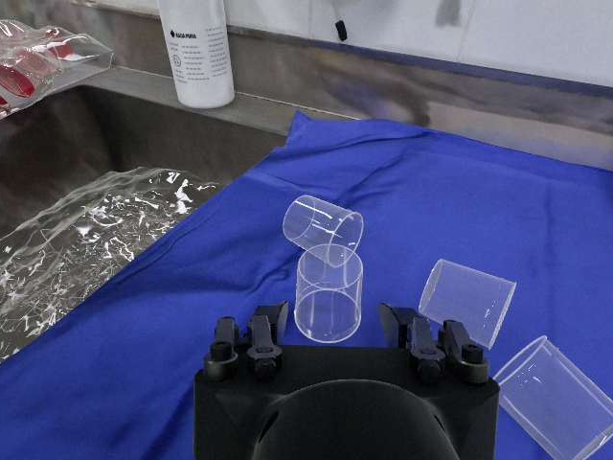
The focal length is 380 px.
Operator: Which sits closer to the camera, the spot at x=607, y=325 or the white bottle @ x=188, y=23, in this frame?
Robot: the spot at x=607, y=325
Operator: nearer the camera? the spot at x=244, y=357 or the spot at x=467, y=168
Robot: the spot at x=244, y=357
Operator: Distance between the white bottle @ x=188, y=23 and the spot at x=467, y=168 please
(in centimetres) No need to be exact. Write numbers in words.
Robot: forty-one centimetres
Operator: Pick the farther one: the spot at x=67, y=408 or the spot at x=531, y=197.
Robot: the spot at x=531, y=197
